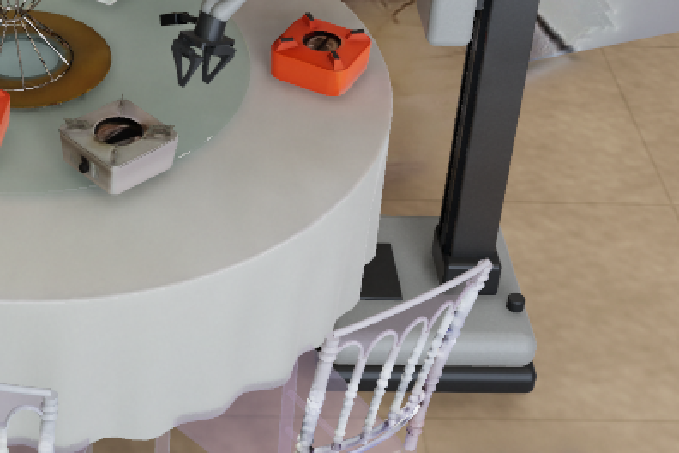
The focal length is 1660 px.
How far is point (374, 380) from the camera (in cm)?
365.6
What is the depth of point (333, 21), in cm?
368.5
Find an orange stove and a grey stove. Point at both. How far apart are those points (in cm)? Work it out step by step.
Orange stove: pixel (307, 55), depth: about 342.4 cm
Grey stove: pixel (126, 134), depth: about 313.7 cm
Difference in the image plane: about 39.4 cm
Depth difference = 342.4 - 313.7 = 28.7 cm
Total distance = sqrt(difference in the image plane^2 + depth difference^2) = sqrt(39.4^2 + 28.7^2) = 48.7 cm
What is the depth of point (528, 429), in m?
3.68
